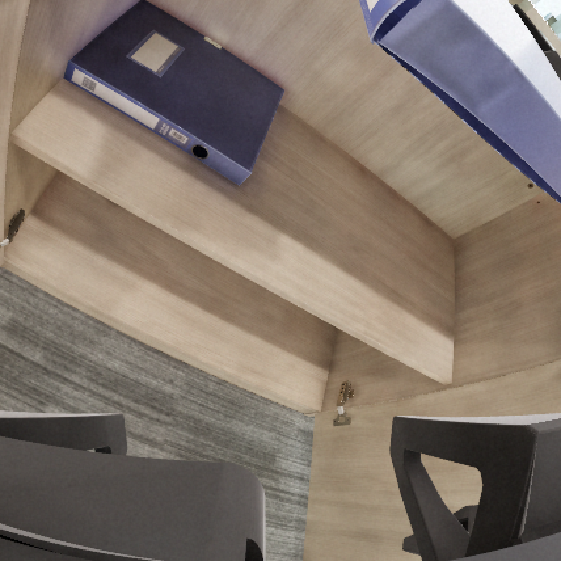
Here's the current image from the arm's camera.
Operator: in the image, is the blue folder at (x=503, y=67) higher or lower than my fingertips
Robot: In the image, the blue folder at (x=503, y=67) appears higher than the fingertips.
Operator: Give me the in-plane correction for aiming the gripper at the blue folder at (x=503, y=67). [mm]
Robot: The offset is 109 mm to the right and 143 mm up.
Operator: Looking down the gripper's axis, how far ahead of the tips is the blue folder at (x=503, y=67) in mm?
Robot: I'd say 35 mm.
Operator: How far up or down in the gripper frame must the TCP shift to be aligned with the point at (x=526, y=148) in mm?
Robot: Around 117 mm up, I think.
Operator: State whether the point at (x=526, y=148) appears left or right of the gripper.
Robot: The answer is right.
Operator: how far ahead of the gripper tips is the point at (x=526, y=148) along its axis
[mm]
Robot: Roughly 80 mm.
